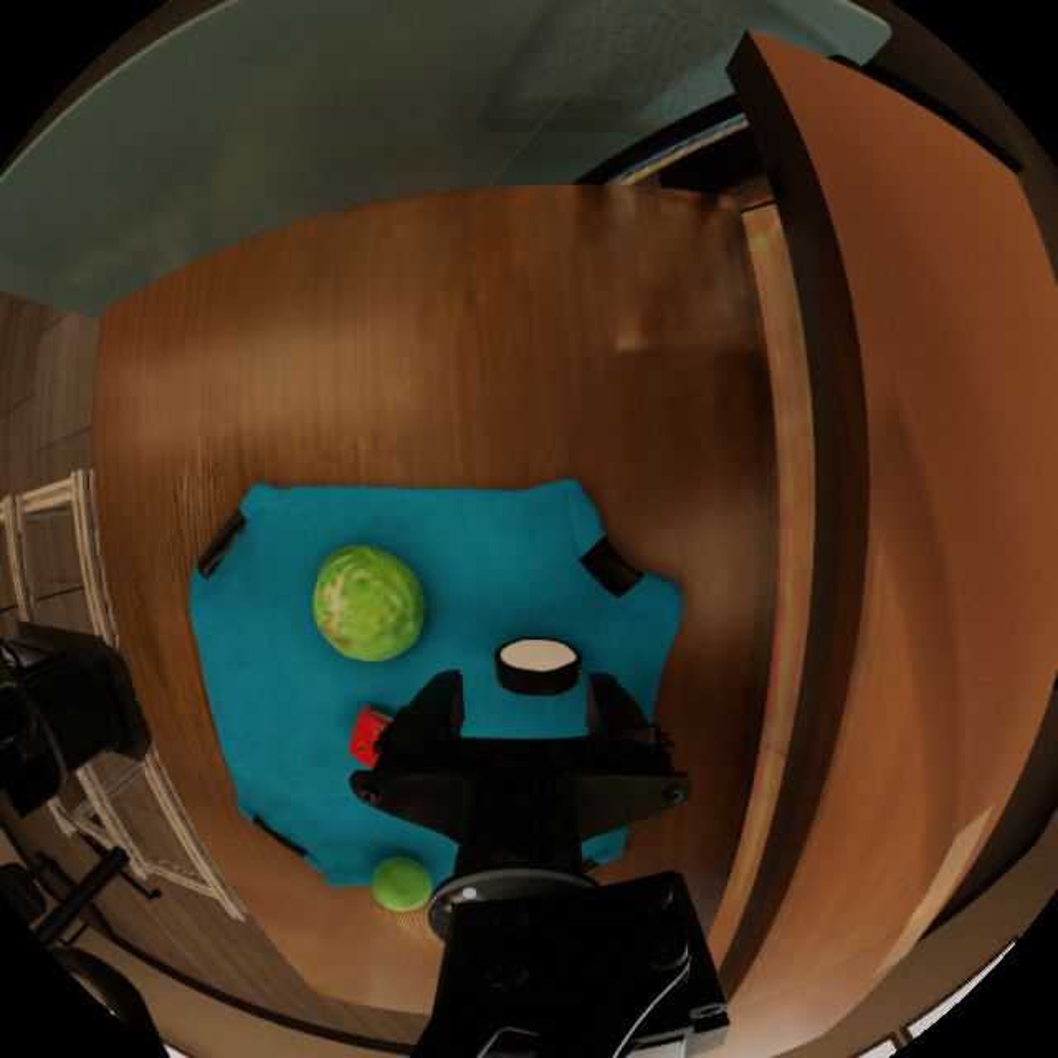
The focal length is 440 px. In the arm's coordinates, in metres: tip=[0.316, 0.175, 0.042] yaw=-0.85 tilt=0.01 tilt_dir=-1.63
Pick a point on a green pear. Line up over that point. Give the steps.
Green pear: at (394, 881)
Going straight down, the gripper lands at: (523, 682)
Error right in the image: about -0.086 m
Error up in the image: about -0.166 m
Image right, in the arm's axes = (cos(yaw), sin(yaw)) = (cos(-0.85), sin(-0.85)) = (0.660, -0.751)
Image up, in the arm's axes = (-sin(yaw), cos(yaw)) = (0.751, 0.660)
Move = error right * image right + error up * image up = -0.086 * (0.660, -0.751) + (-0.166) * (0.751, 0.660) = (-0.181, -0.045) m
Goal = tip + move = (0.316, 0.175) + (-0.181, -0.045) = (0.135, 0.130) m
Distance to move = sqrt((-0.181)^2 + (-0.045)^2) = 0.187 m
Lined up before moving (within 0.02 m)? 0.187 >= 0.02, so no
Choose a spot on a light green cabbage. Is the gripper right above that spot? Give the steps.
Light green cabbage: at (400, 602)
Going straight down, the gripper lands at: (523, 682)
Error right in the image: about -0.059 m
Error up in the image: about 0.031 m
Image right, in the arm's axes = (cos(yaw), sin(yaw)) = (cos(-0.85), sin(-0.85)) = (0.660, -0.751)
Image up, in the arm's axes = (-sin(yaw), cos(yaw)) = (0.751, 0.660)
Move = error right * image right + error up * image up = -0.059 * (0.660, -0.751) + 0.031 * (0.751, 0.660) = (-0.016, 0.065) m
Goal = tip + move = (0.316, 0.175) + (-0.016, 0.065) = (0.300, 0.240) m
Distance to move = sqrt((-0.016)^2 + 0.065^2) = 0.067 m
Lined up (within 0.02 m)? 0.067 >= 0.02, so no
